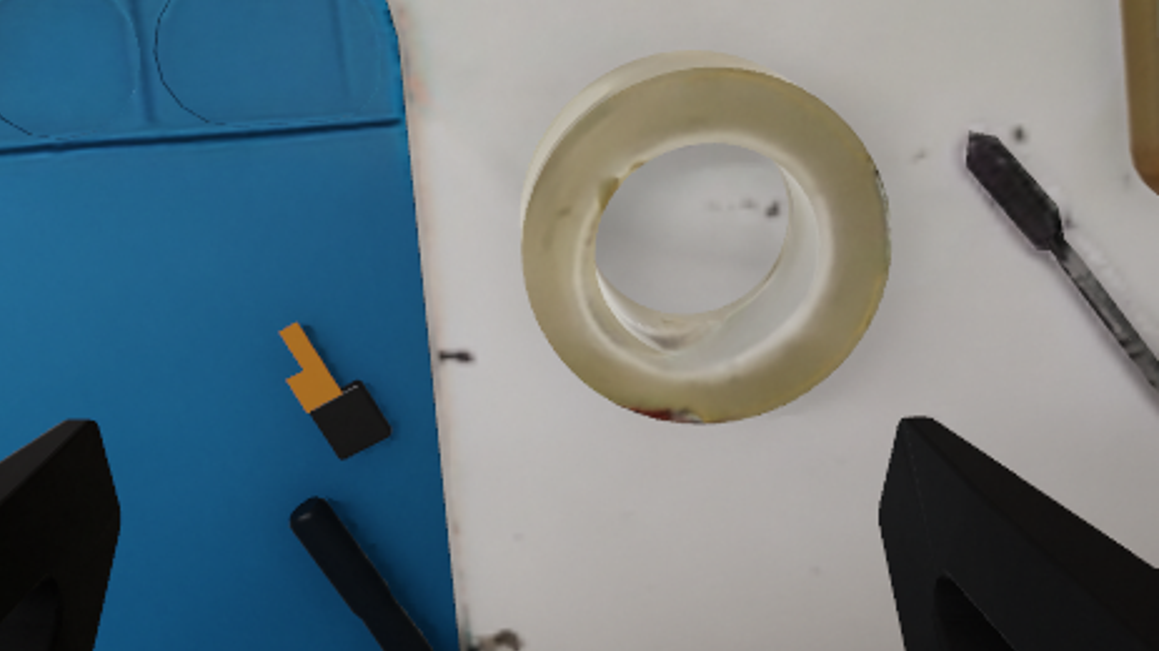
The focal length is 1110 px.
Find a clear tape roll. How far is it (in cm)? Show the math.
Position in the image: (707, 381)
Edges: (705, 50), (705, 425)
Span in pixels = 425 - 50 = 375 px
Real span ≈ 6.5 cm
Depth = focal length · real span / span in pixels = 1110 · 6.5 / 375 = 19.2 cm
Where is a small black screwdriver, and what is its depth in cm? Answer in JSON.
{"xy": [341, 549], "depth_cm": 21.6}
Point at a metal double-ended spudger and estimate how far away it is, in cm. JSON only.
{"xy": [1030, 209], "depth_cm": 20.8}
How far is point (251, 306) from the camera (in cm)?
21.2
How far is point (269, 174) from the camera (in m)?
0.205
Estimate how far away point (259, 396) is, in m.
0.216
